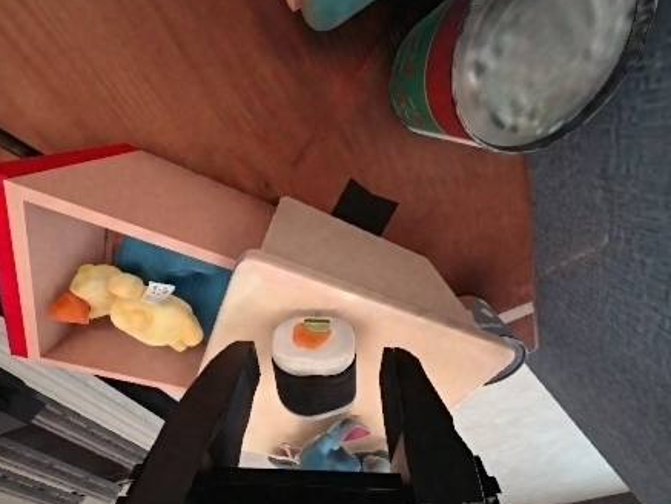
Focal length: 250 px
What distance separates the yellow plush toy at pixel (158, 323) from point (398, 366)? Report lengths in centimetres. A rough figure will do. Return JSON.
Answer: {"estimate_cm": 13}
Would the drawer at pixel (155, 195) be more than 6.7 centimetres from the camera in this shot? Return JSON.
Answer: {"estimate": true}
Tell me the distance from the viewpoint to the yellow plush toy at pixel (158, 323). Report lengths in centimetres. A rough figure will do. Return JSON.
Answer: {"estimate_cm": 13}
